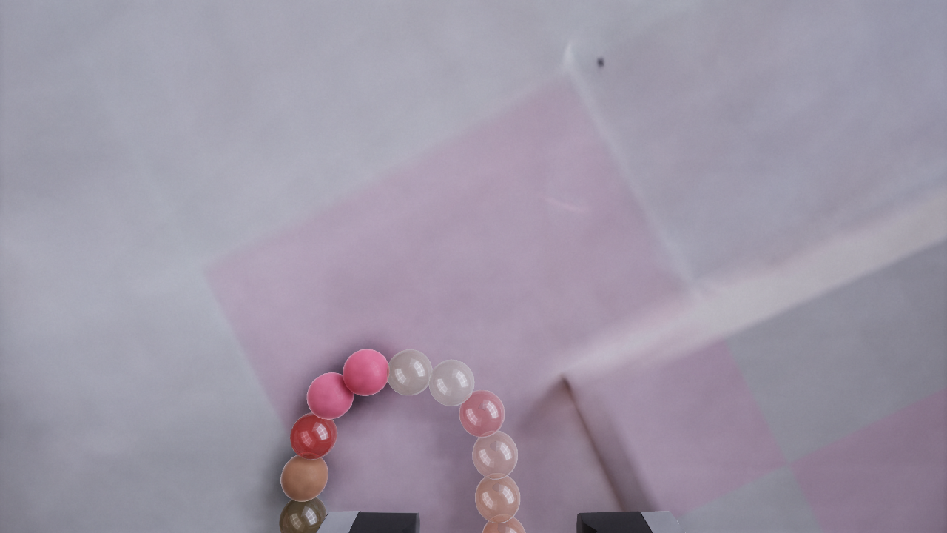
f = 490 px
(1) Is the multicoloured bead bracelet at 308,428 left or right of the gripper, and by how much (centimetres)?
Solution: Looks like 4.2 cm to the left.
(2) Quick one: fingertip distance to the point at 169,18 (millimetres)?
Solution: Around 136 mm to the point at 169,18.
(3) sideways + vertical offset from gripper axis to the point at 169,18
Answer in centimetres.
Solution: Go 7.8 cm to the left and 10.6 cm up.
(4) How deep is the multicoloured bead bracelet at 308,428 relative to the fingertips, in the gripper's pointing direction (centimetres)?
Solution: That'd be 2.5 cm.
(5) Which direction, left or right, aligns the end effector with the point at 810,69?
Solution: Pretty sure it's right.
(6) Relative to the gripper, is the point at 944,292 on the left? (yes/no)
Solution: no
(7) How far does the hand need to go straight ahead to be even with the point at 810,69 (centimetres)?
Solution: Close to 3.4 cm.
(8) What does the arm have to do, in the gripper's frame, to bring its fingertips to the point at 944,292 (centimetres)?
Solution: Using the gripper's own axes, the move from the fingertips to the point at 944,292 is 10.3 cm to the right, 4.1 cm up and 3.3 cm forward.
